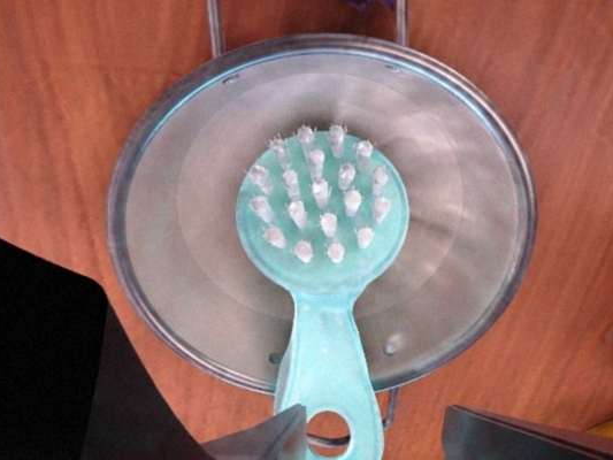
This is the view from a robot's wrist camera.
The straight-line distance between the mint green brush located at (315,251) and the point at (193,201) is 4 cm.
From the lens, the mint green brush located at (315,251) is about 11 cm away.
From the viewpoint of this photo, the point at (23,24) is 11 cm away.
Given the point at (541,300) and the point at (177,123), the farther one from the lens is the point at (541,300).
